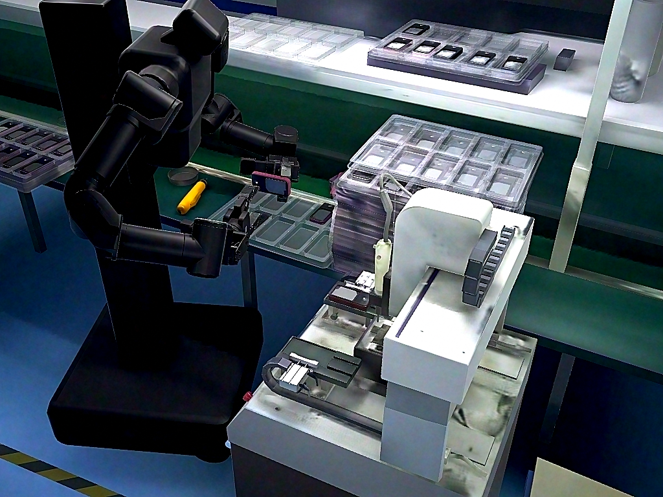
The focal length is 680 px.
Measured in 3D, the distance from pixel x=242, y=134 to the empty clear tray seen at x=260, y=39 is 0.32 meters.
Relative to the camera, pixel x=110, y=338 sits at a depth of 2.37 meters.
The actual distance between pixel x=438, y=334 and pixel x=401, y=391 is close to 0.14 meters.
The depth of the empty clear tray seen at x=260, y=39 is 2.19 meters.
Of pixel x=242, y=134 and pixel x=438, y=334, the camera is closer to pixel x=438, y=334.
Pixel x=455, y=74 and pixel x=102, y=424 sit about 1.50 meters from each other.
